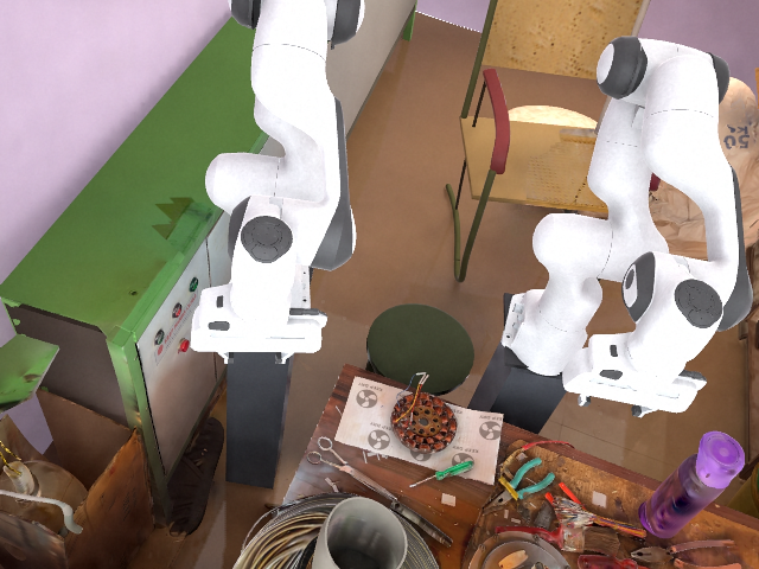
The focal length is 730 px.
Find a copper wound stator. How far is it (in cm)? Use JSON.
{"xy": [441, 435], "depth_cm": 143.8}
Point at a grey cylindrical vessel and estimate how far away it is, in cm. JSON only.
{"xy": [352, 529], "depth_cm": 106.6}
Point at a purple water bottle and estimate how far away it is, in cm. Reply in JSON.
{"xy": [674, 492], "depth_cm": 129.4}
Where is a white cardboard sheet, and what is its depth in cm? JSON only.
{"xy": [352, 428], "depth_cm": 143.6}
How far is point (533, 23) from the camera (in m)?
2.442
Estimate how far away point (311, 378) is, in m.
2.425
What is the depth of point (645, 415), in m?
2.553
